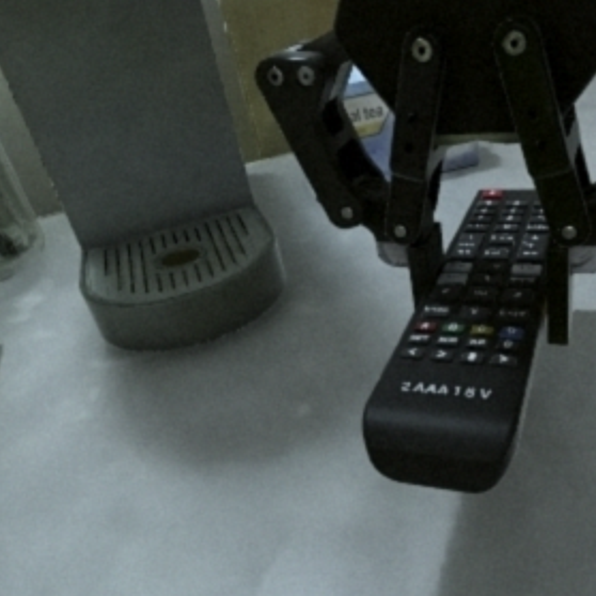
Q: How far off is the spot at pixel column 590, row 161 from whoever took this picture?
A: 440 mm
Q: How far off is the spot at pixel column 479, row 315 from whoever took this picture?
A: 191 mm
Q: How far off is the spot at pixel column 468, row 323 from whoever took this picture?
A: 190 mm
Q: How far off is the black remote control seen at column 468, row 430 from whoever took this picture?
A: 152 mm
